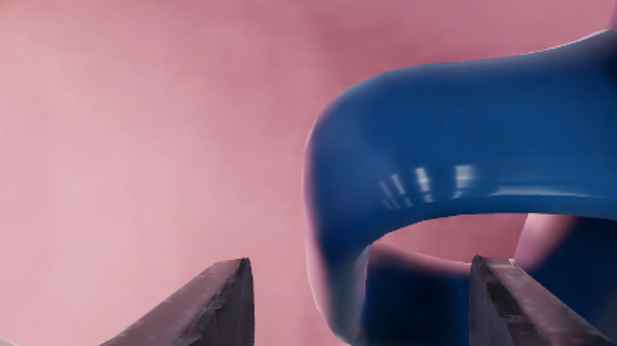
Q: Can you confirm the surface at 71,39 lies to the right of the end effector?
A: No.
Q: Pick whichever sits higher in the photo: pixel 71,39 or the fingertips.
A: Pixel 71,39.
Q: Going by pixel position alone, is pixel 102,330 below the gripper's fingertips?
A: Yes.
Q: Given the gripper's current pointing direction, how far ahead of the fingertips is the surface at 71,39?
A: 9.9 cm.
